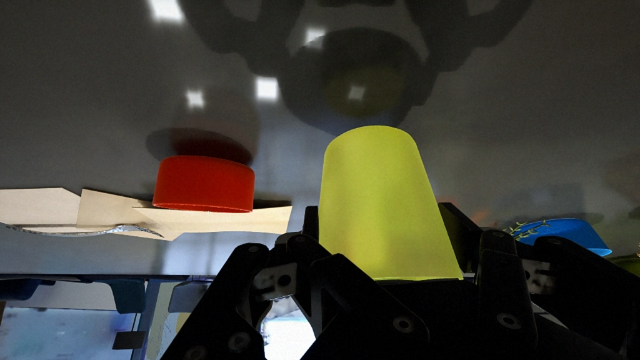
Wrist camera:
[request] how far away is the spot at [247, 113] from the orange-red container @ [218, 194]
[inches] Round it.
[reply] Around 2 inches.
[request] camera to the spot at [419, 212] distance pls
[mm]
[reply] Roughly 132 millimeters.
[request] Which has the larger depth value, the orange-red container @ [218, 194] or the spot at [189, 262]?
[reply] The spot at [189, 262] lies farther out.
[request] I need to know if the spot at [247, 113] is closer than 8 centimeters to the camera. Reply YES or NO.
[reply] NO.
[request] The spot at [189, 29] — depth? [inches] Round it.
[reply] Depth: 5 inches.
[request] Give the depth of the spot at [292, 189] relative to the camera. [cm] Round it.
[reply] Roughly 29 centimeters from the viewpoint.
